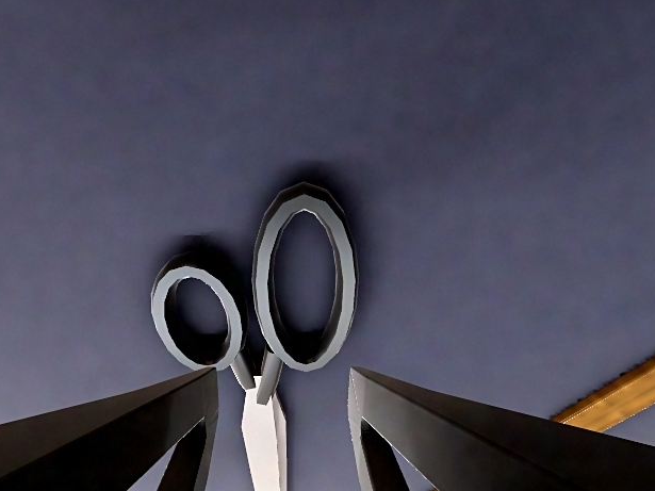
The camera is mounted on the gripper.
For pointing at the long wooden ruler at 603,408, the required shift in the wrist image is down.
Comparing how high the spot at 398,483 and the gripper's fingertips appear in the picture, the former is lower.
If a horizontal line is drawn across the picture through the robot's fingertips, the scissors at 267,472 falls below it.
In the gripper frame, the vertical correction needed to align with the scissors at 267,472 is 9.9cm down.
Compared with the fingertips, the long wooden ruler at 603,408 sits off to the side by 15.2cm to the right.
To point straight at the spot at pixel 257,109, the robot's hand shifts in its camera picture up.
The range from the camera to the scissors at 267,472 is 19.0cm.
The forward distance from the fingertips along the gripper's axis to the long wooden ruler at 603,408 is 5.9cm.
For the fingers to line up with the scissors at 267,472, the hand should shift 0.9cm to the left.
